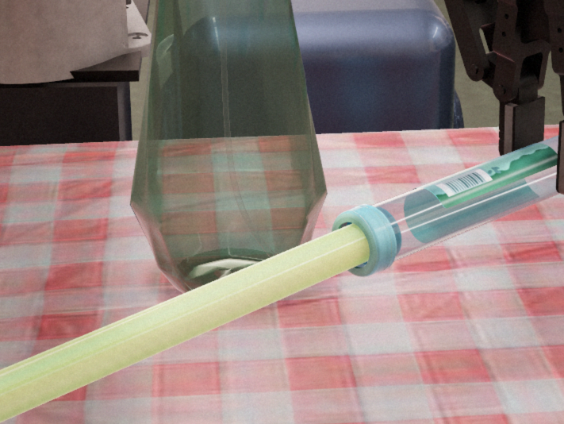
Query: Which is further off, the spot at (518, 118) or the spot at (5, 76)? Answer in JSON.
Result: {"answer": "spot at (5, 76)"}
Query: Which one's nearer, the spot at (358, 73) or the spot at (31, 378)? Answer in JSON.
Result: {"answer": "spot at (31, 378)"}
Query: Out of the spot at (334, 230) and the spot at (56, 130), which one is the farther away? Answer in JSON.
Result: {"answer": "spot at (56, 130)"}
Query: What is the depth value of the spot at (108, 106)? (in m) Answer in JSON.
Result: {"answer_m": 1.165}
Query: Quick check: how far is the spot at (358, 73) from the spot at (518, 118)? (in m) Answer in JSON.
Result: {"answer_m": 0.436}
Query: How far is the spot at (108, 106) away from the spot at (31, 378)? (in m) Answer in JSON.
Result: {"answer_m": 0.587}
